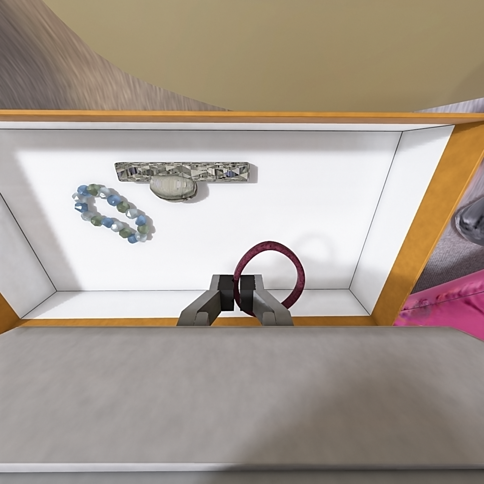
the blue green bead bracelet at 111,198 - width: 3cm
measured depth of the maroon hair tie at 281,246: 11cm
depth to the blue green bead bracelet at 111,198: 16cm
